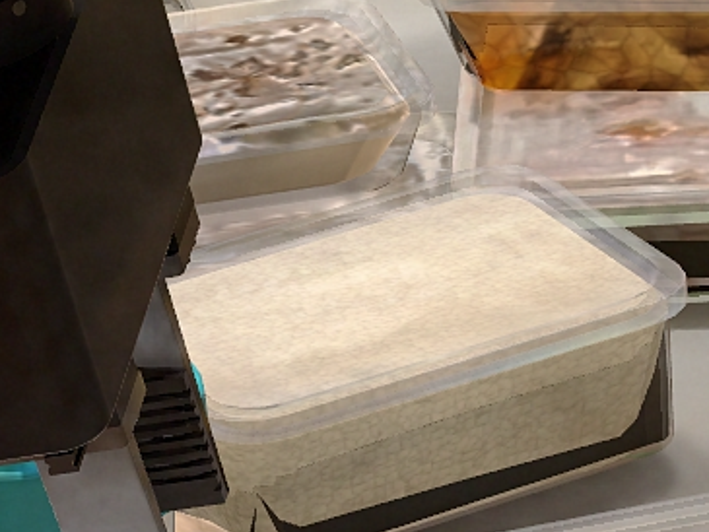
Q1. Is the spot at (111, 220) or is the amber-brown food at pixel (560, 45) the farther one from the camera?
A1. amber-brown food at pixel (560, 45)

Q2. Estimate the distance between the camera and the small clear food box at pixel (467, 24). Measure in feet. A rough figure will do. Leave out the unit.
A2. 6

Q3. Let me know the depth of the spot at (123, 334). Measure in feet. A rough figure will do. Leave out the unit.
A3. 4

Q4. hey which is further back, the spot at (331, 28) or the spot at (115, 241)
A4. spot at (331, 28)

